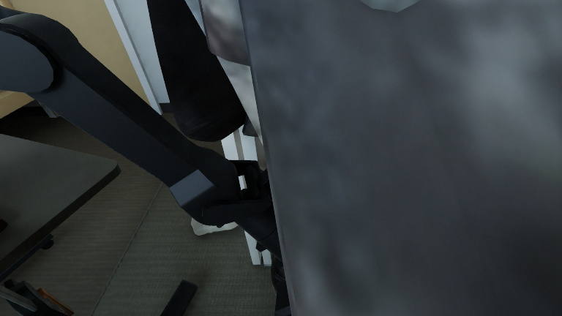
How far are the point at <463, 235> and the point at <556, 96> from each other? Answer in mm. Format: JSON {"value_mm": 69}
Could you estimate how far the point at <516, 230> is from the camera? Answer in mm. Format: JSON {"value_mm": 92}
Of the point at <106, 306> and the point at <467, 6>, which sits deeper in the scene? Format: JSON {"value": "point at <106, 306>"}
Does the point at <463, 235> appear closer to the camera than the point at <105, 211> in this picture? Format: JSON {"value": true}
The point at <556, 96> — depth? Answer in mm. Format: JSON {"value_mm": 94}
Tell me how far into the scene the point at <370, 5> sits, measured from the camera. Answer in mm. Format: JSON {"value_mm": 115}
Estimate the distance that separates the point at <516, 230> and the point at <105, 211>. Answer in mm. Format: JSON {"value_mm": 1591}
